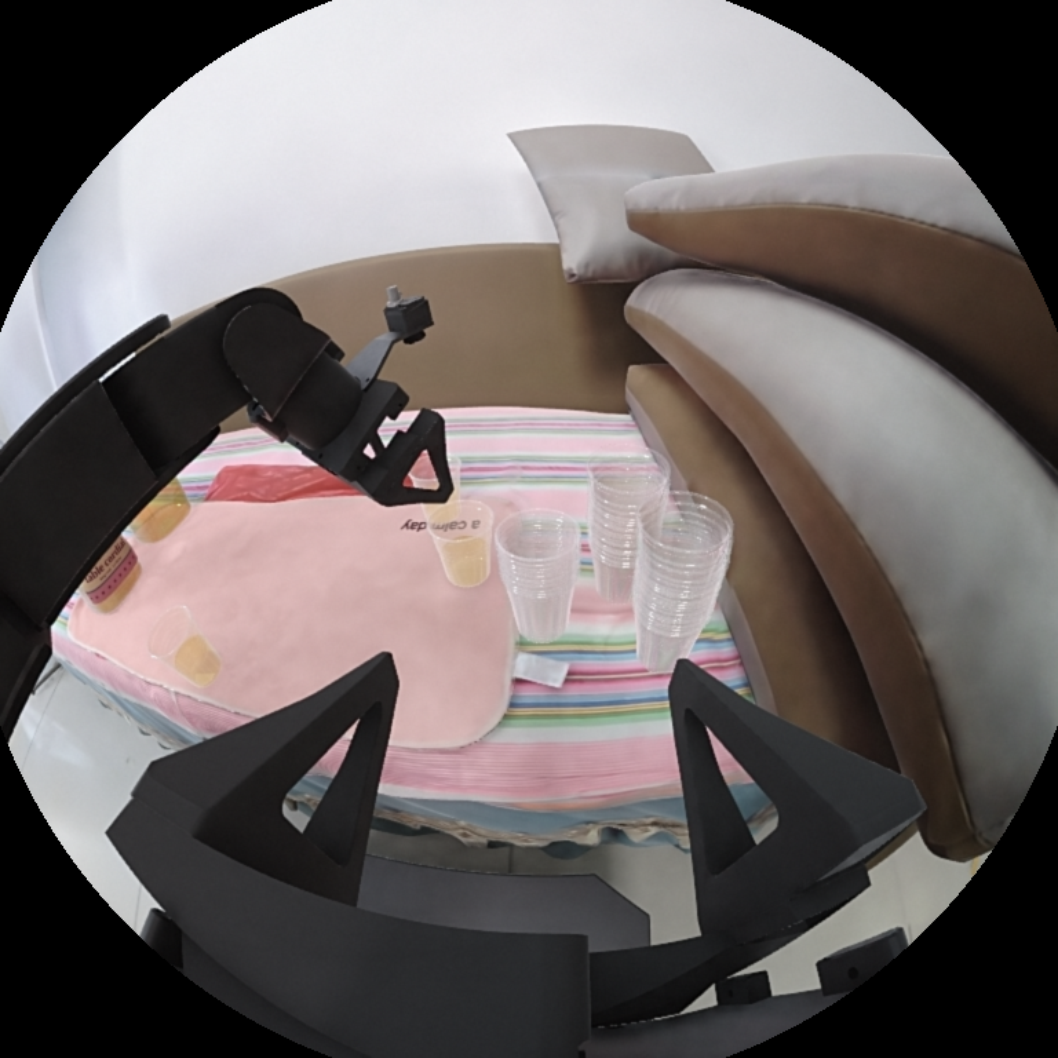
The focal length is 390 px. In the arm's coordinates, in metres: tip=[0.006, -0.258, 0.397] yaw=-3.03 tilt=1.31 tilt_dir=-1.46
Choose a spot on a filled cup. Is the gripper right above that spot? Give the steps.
Filled cup: at (464, 547)
Going straight down, the gripper lands at: (530, 827)
Error right in the picture ~ -0.066 m
Error up in the picture ~ 0.209 m
Picture right, in the arm's axes = (cos(yaw), sin(yaw)) = (cos(-3.03), sin(-3.03)) = (-0.994, -0.111)
Picture up, in the arm's axes = (-sin(yaw), cos(yaw)) = (0.111, -0.994)
Move = error right * picture right + error up * picture up = -0.066 * (-0.994, -0.111) + 0.209 * (0.111, -0.994) = (0.089, -0.200) m
Target = tip + move = (0.006, -0.258) + (0.089, -0.200) = (0.095, -0.458) m
Length of the move = sqrt(0.089**2 + (-0.200)**2) = 0.219 m
Lined up (within 0.02 m)? 0.219 >= 0.02, so no
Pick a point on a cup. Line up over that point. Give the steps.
Cup: at (714, 515)
Going straight down, the gripper lands at: (530, 827)
Error right in the picture ~ 0.127 m
Error up in the picture ~ 0.152 m
Picture right, in the arm's axes = (cos(yaw), sin(yaw)) = (cos(-3.03), sin(-3.03)) = (-0.994, -0.111)
Picture up, in the arm's axes = (-sin(yaw), cos(yaw)) = (0.111, -0.994)
Move = error right * picture right + error up * picture up = 0.127 * (-0.994, -0.111) + 0.152 * (0.111, -0.994) = (-0.109, -0.165) m
Target = tip + move = (0.006, -0.258) + (-0.109, -0.165) = (-0.103, -0.423) m
Length of the move = sqrt((-0.109)**2 + (-0.165)**2) = 0.198 m
Lined up already (within 0.02 m)? 0.198 >= 0.02, so no
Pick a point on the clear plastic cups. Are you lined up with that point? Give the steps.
Clear plastic cups: at (518, 558)
Going straight down, the gripper lands at: (530, 827)
Error right in the picture ~ -0.012 m
Error up in the picture ~ 0.145 m
Picture right, in the arm's axes = (cos(yaw), sin(yaw)) = (cos(-3.03), sin(-3.03)) = (-0.994, -0.111)
Picture up, in the arm's axes = (-sin(yaw), cos(yaw)) = (0.111, -0.994)
Move = error right * picture right + error up * picture up = -0.012 * (-0.994, -0.111) + 0.145 * (0.111, -0.994) = (0.028, -0.143) m
Target = tip + move = (0.006, -0.258) + (0.028, -0.143) = (0.034, -0.401) m
Length of the move = sqrt(0.028**2 + (-0.143)**2) = 0.146 m
Lined up (within 0.02 m)? 0.146 >= 0.02, so no
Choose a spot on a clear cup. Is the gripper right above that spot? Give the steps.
Clear cup: at (185, 641)
Going straight down, the gripper lands at: (530, 827)
Error right in the picture ~ -0.326 m
Error up in the picture ~ 0.067 m
Picture right, in the arm's axes = (cos(yaw), sin(yaw)) = (cos(-3.03), sin(-3.03)) = (-0.994, -0.111)
Picture up, in the arm's axes = (-sin(yaw), cos(yaw)) = (0.111, -0.994)
Move = error right * picture right + error up * picture up = -0.326 * (-0.994, -0.111) + 0.067 * (0.111, -0.994) = (0.331, -0.030) m
Target = tip + move = (0.006, -0.258) + (0.331, -0.030) = (0.337, -0.288) m
Length of the move = sqrt(0.331**2 + (-0.030)**2) = 0.332 m
Lined up (within 0.02 m)? 0.332 >= 0.02, so no
